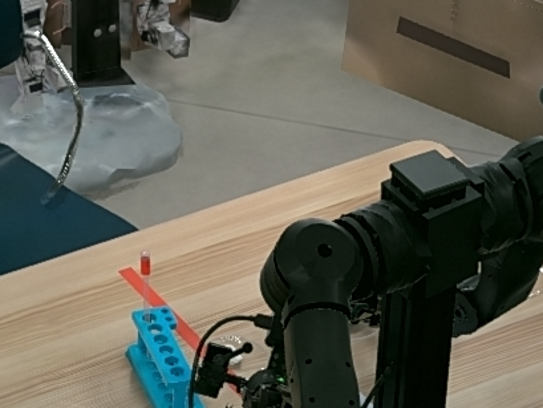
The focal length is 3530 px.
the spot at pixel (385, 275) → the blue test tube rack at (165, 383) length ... 0.54 m.
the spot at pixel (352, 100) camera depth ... 6.28 m.
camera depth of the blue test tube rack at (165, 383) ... 4.28 m.
